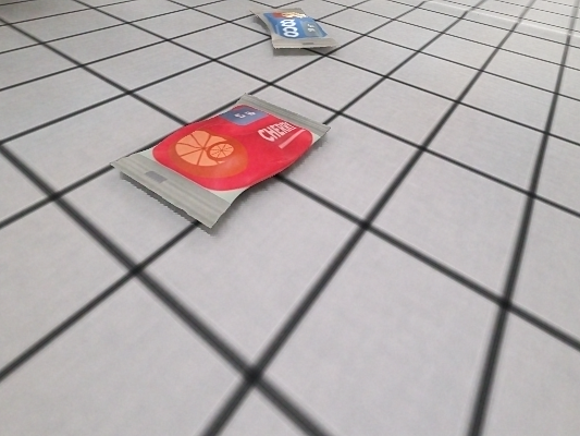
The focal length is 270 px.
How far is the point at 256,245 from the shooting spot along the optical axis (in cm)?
7.3

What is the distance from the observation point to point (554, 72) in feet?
0.486

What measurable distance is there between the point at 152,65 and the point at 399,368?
161mm

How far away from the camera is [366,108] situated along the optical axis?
0.386 ft

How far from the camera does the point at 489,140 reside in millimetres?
104

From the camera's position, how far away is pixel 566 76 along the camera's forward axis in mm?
145

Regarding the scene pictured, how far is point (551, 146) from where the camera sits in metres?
0.102

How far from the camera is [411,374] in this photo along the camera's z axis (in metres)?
0.053

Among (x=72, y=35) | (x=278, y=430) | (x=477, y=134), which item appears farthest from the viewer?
(x=72, y=35)

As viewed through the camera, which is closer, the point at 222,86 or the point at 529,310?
the point at 529,310

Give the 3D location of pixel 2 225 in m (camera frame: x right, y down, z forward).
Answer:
(-0.075, 0.002, 0.077)

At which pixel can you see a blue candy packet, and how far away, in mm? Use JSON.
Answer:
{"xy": [301, 33], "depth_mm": 157}

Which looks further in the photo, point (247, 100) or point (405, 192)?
point (247, 100)

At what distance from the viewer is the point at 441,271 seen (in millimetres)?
68

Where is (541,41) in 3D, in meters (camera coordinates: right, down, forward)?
(0.181, -0.126, 0.180)

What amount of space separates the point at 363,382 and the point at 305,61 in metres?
0.150

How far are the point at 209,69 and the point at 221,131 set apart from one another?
6.7cm

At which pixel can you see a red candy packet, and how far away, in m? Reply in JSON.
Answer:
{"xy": [220, 145], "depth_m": 0.086}

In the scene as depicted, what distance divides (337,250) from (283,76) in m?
0.102
